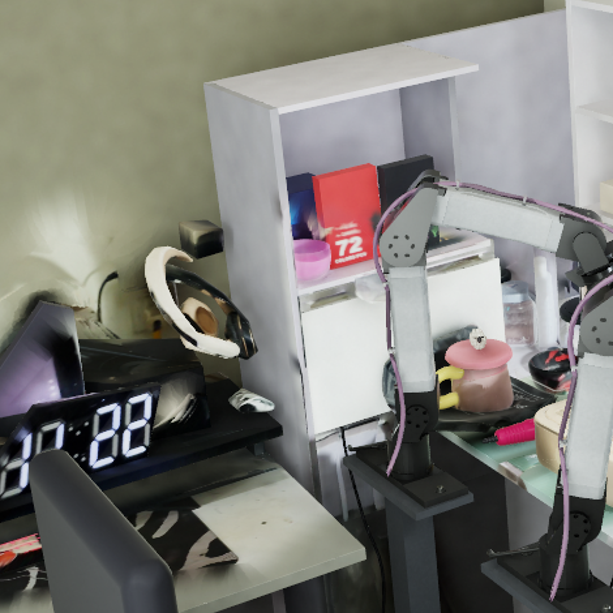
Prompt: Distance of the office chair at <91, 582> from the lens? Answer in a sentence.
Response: From the viewpoint of this photo, the office chair at <91, 582> is 1.79 m away.

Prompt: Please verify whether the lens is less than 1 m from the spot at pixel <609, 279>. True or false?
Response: False.

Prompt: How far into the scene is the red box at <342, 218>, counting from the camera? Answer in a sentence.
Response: Looking through the camera, the red box at <342, 218> is about 2.55 m away.

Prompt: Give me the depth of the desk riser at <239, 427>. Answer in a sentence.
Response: The range from the camera to the desk riser at <239, 427> is 2.57 m.

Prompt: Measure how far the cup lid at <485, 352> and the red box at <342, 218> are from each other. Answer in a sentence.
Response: Measured point to point, the cup lid at <485, 352> and the red box at <342, 218> are 0.32 m apart.

